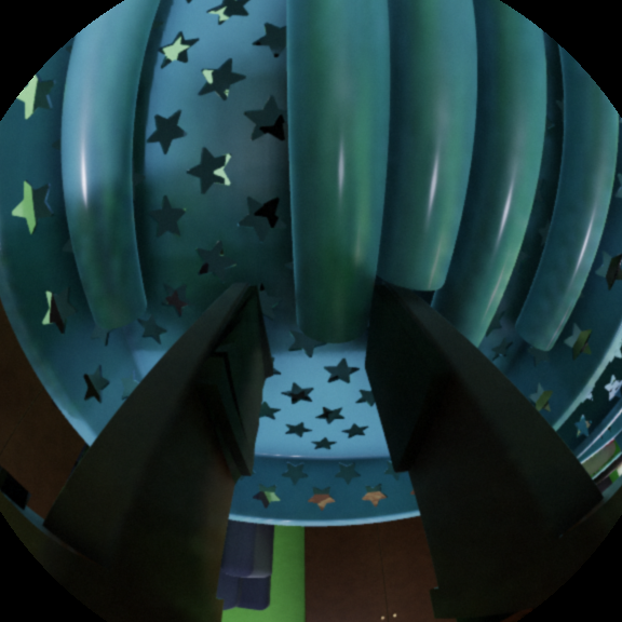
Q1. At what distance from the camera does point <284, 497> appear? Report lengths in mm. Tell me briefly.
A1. Looks like 95 mm.

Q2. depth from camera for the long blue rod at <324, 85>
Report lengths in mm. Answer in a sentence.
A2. The depth is 29 mm.

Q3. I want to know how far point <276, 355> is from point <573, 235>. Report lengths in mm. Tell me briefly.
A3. Around 100 mm, point to point.

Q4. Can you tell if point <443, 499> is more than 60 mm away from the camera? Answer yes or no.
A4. No

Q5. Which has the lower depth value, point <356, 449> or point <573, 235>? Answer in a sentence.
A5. I'd say point <573, 235>.

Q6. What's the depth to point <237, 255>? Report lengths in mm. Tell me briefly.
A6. Somewhere near 62 mm.

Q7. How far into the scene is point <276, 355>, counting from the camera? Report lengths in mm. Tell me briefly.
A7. Approximately 79 mm.

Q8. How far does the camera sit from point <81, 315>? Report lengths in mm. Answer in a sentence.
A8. Its depth is about 52 mm.

